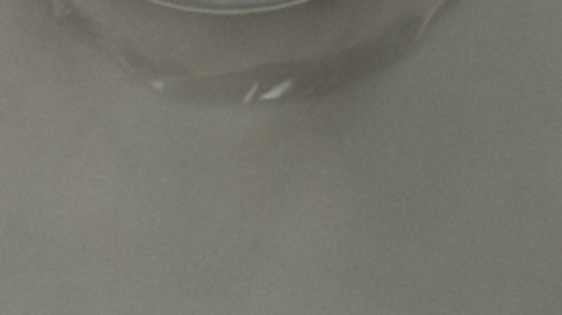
From where this photo was taken, how far away is point (272, 176), in feet? Round it. Digits only. Answer: 4
How far into the scene is point (392, 135), counting from the camera, in feet? Round it. Digits only. Answer: 4
For this image, determine the depth of point (272, 124). Report lengths in feet. Round it. Digits only. Answer: 4
Looking at this photo, what's the depth of point (175, 178), in feet? Round it. Digits only. Answer: 4
i need the depth for point (499, 163)
Report lengths in feet. Round it. Digits only. Answer: 4
